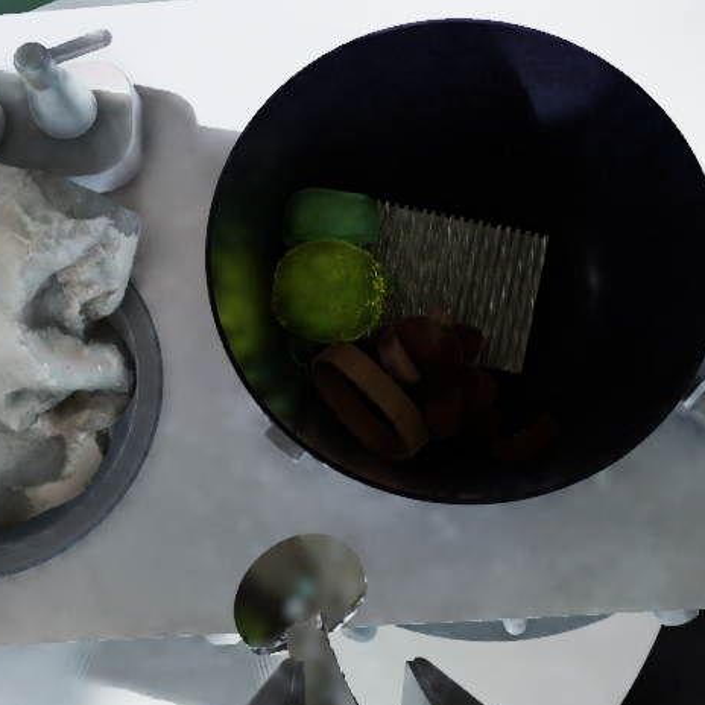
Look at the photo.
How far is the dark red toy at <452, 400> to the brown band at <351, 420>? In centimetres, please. 3.9cm or so.
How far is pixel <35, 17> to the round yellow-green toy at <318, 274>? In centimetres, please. 22.7cm or so.
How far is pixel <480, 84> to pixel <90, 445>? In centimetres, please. 22.7cm or so.
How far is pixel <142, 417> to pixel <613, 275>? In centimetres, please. 20.5cm or so.
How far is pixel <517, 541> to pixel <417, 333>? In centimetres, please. 11.0cm or so.
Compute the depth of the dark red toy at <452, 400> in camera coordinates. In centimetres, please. The camera is 28.0cm from the dark red toy at <452, 400>.
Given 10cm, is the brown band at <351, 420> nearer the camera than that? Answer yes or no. No.
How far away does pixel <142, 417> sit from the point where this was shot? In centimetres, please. That's 34.1cm.
